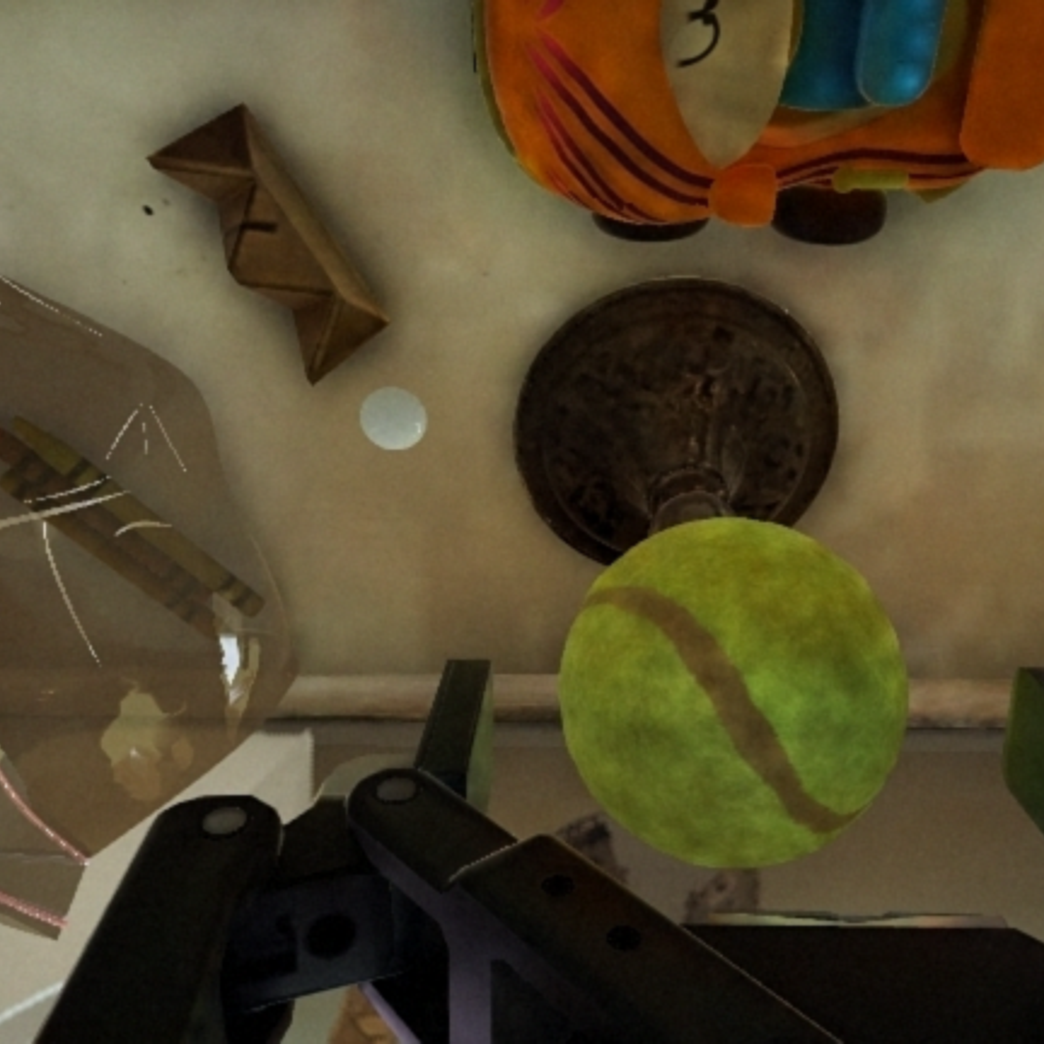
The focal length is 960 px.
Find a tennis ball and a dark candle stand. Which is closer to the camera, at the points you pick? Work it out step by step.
Tennis ball: at (685, 733), depth ~ 15.2 cm
Dark candle stand: at (685, 409), depth ~ 25.5 cm
Comparison: 15.2 < 25.5
Closer: tennis ball
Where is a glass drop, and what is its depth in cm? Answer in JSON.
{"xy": [395, 412], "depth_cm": 27.0}
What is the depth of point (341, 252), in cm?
25.3
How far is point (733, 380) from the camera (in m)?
0.26
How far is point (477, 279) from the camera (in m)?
0.26
